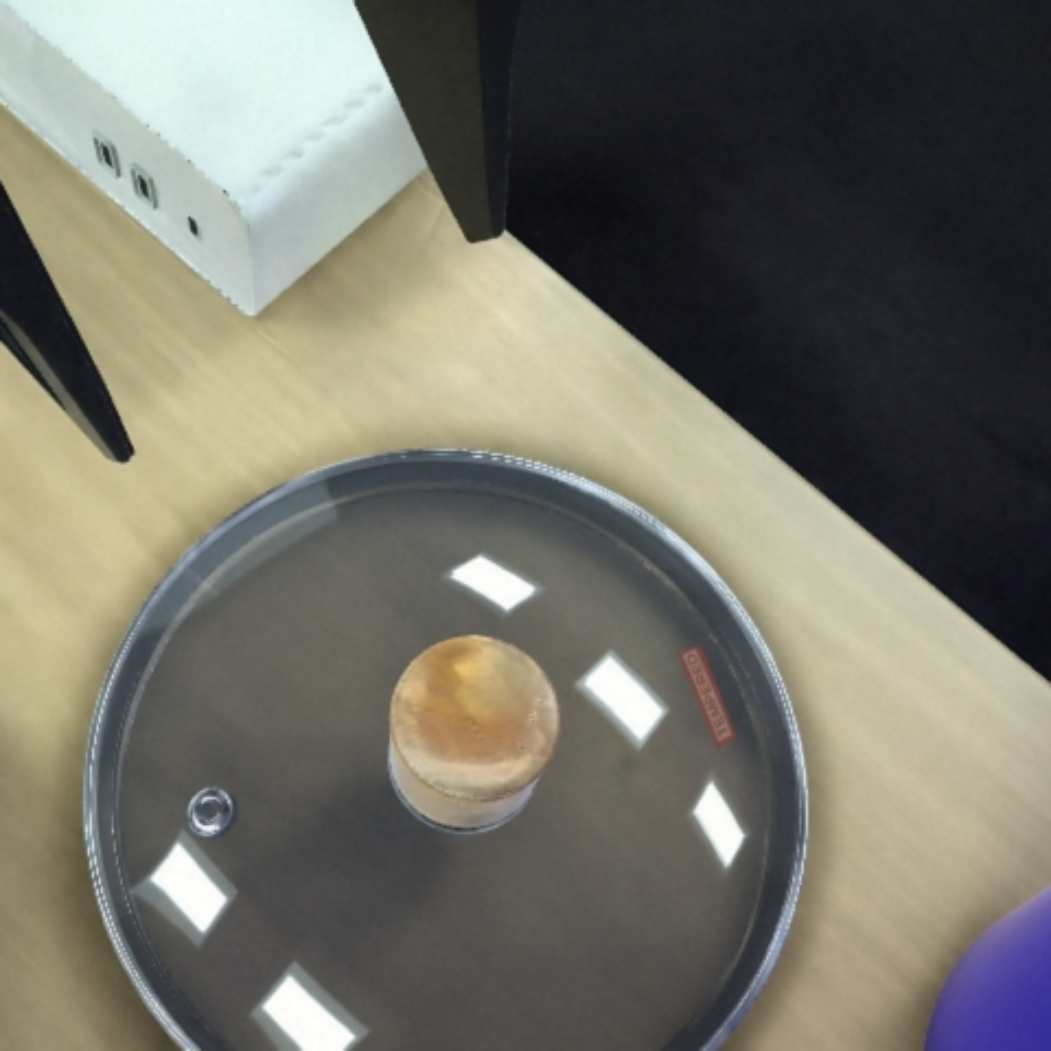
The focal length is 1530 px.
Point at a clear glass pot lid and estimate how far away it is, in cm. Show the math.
Pixel: (583, 835)
Endpoints: (85, 749), (803, 749)
Size in the image = 803 - 85 = 718 px
True size ≈ 17.0 cm
Distance from the camera = focal length · true size / size in the image = 1530 · 17.0 / 718 = 36.2 cm
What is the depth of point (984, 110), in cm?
145.4
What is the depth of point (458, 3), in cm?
24.1
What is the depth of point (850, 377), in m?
1.315
